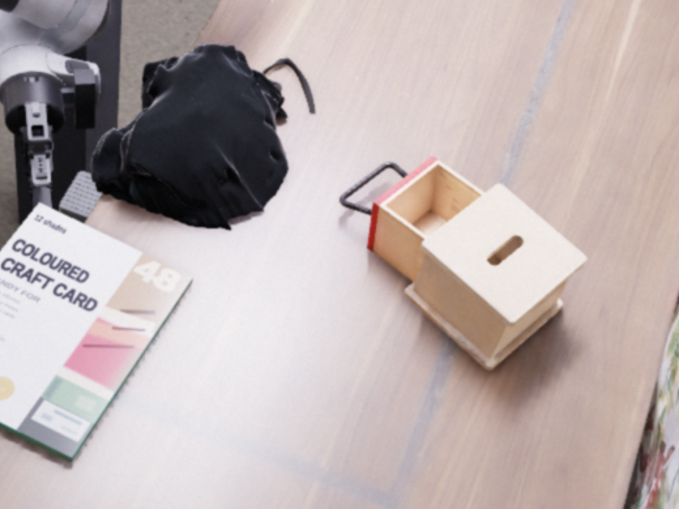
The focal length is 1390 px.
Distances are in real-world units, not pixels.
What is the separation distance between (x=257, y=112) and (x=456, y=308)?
364mm

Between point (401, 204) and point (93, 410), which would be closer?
point (93, 410)

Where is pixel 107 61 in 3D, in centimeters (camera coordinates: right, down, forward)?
(-40.1, -33.4, 244.3)

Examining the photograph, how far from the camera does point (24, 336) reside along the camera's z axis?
1.63 m

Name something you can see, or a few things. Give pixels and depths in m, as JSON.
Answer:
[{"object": "wooden box", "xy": [485, 283], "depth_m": 1.650}, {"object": "red fronted wooden drawer", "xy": [436, 202], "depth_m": 1.821}, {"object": "coloured craft card pack", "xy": [67, 371], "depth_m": 1.611}]

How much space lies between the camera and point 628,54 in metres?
2.07

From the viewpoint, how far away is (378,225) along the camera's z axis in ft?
5.73

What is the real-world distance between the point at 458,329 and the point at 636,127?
47.1 centimetres

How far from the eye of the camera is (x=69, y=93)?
1.84m

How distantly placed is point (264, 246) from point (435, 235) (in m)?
0.23

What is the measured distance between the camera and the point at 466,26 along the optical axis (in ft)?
6.72

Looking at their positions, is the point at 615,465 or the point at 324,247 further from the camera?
the point at 324,247

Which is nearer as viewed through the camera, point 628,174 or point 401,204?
point 401,204

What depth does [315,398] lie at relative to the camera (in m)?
1.66

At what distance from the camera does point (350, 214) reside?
5.967 ft

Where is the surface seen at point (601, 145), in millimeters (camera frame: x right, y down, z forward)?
(370, -154, 1956)

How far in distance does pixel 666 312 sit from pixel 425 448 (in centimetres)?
39.8

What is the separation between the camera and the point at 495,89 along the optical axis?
6.515ft
